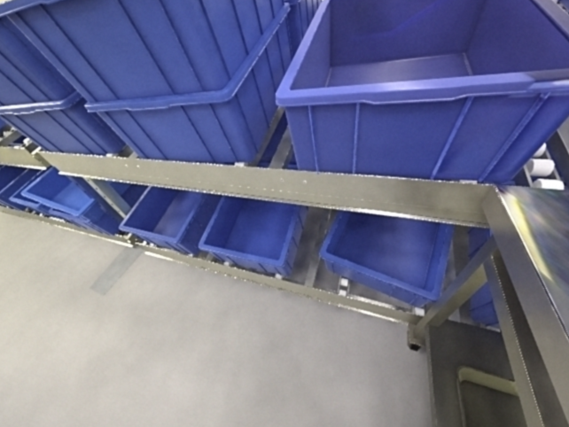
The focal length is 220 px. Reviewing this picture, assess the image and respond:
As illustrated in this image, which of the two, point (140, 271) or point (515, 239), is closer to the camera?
point (515, 239)

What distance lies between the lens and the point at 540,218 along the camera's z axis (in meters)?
0.301

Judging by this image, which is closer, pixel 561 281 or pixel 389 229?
pixel 561 281

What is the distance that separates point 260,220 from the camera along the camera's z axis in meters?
1.099

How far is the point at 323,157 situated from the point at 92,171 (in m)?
0.802

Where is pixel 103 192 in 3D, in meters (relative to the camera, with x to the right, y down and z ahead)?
(-0.792, -0.093, 0.967)

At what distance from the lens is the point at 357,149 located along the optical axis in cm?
38.0

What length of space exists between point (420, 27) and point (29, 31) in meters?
0.813

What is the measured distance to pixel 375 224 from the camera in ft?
3.222

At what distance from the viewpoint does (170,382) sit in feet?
2.870

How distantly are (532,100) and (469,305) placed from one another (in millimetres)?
917

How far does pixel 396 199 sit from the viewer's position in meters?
0.435

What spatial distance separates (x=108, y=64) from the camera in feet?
1.275

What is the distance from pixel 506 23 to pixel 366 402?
1032 millimetres

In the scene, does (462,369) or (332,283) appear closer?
(462,369)

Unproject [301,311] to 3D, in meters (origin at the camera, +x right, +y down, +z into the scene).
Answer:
(0.077, 0.422, 0.981)

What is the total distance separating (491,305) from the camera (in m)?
0.637

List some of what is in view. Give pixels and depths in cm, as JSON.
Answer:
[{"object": "blue bin", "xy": [121, 29], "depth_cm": 33.3}]
